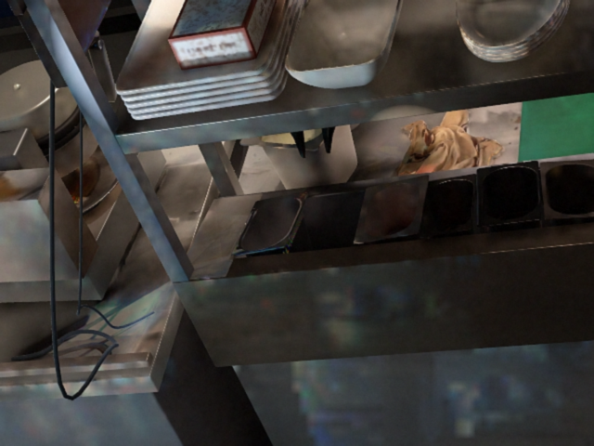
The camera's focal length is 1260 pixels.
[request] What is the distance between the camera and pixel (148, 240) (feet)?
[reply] 7.5 feet
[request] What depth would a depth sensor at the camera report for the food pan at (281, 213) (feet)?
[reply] 7.1 feet
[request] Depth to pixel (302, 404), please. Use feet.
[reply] 7.3 feet
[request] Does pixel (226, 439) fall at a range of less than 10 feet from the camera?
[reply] yes
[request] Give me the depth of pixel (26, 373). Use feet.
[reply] 6.9 feet
